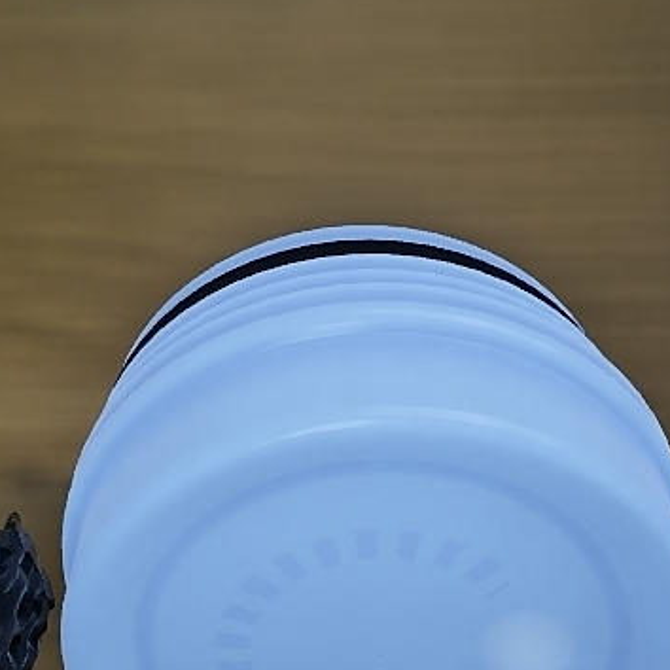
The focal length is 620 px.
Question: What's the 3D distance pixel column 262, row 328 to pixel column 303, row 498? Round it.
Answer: ~2 centimetres

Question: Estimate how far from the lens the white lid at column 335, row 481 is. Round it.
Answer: Looks like 6 centimetres.

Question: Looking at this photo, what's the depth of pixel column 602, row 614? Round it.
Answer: The camera is 7 centimetres from pixel column 602, row 614.

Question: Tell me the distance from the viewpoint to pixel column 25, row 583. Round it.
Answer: Close to 9 centimetres.

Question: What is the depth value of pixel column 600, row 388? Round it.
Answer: About 7 centimetres from the camera.

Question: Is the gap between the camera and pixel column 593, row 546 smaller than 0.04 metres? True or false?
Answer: False

